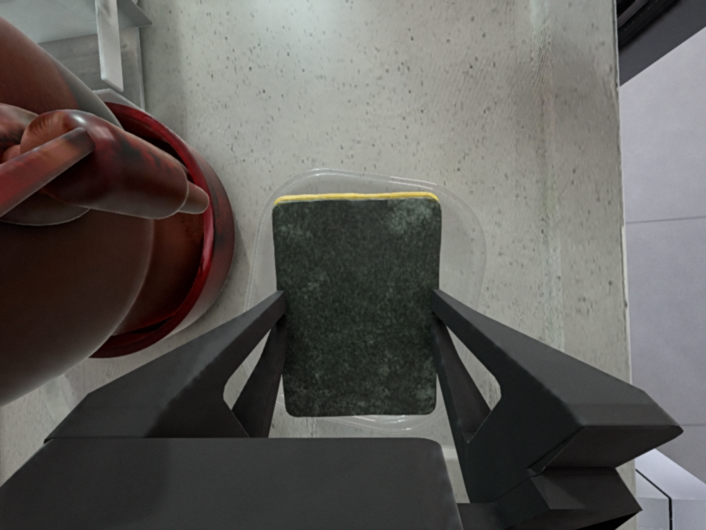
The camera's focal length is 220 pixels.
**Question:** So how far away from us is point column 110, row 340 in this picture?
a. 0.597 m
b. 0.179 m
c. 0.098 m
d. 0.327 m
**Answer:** b

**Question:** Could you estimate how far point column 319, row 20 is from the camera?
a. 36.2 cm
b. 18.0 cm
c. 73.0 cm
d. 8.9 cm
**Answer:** b

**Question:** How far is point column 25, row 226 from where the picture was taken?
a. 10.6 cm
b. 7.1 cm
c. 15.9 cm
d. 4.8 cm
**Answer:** b

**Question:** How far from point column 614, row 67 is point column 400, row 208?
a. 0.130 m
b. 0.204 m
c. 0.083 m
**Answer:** b

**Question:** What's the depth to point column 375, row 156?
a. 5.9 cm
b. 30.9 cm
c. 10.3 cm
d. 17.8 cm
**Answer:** d

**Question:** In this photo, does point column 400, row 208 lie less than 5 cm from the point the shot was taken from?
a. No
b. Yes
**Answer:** a

